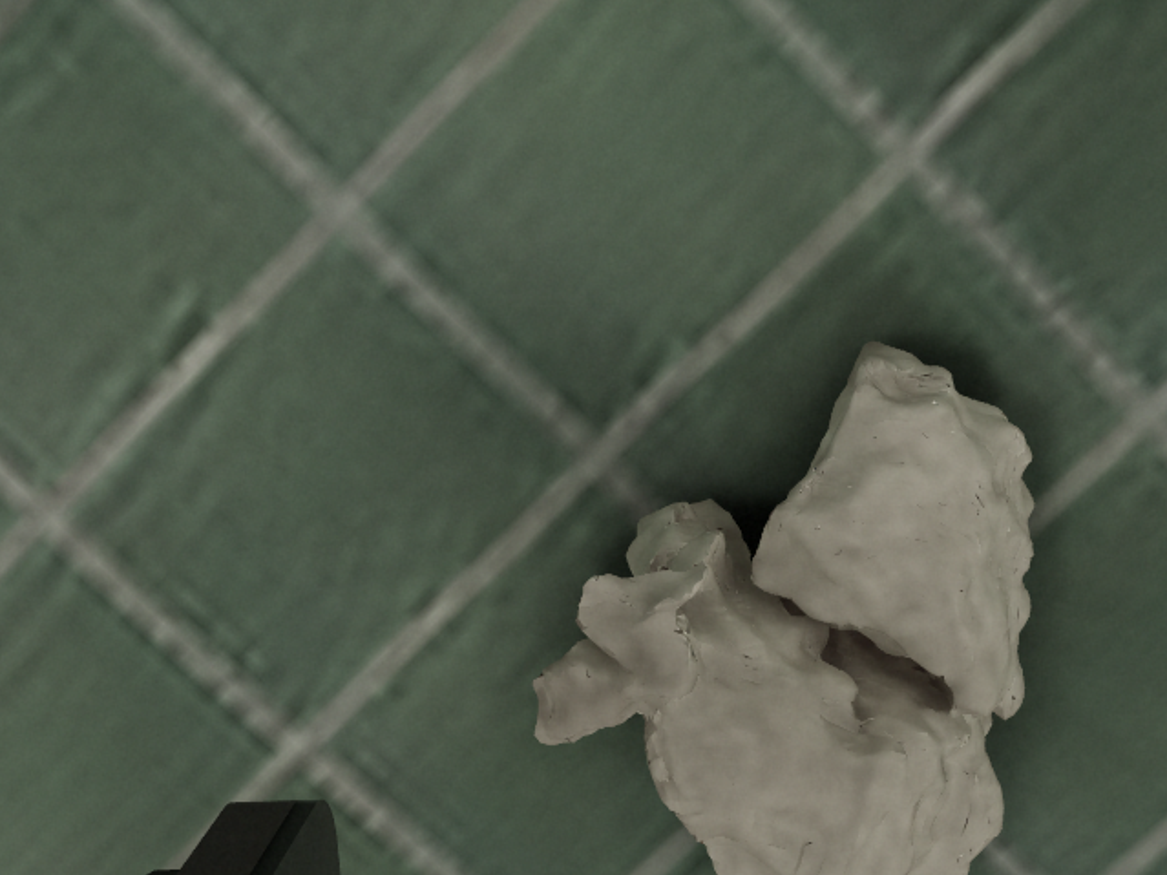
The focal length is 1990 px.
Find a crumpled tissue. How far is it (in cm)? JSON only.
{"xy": [850, 804], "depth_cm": 19.6}
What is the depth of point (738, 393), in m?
0.218
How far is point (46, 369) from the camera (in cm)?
21.7
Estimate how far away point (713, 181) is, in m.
0.213
